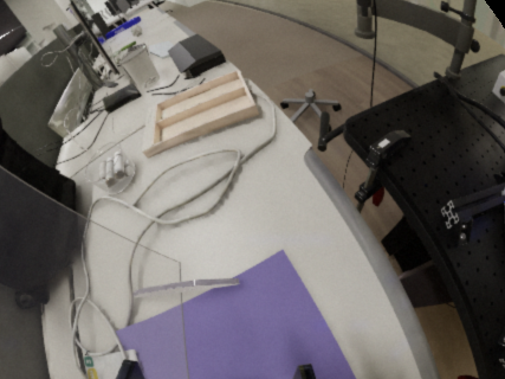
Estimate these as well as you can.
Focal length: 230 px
Prompt: How far apart sideways are the gripper tips and the surface at (x=466, y=236), and in what direction?
Response: Right by 13.1 inches.

Prompt: I want to touch the surface at (x=473, y=248). How should I move, in my own frame?
Response: Right by 13.7 inches, up by 0.2 inches and forward by 3.0 inches.

Prompt: Looking at the gripper, is the surface at (x=261, y=232) off to its left or its right?
Response: Right.

Prompt: The surface at (x=466, y=236) relative to the end effector axis, up/down, as seen from the wrist camera?
Response: Up by 0.7 inches.

Prompt: Teleop check — nudging the hand 4.7 inches forward, would it still be short of the surface at (x=466, y=236)?
Response: No.

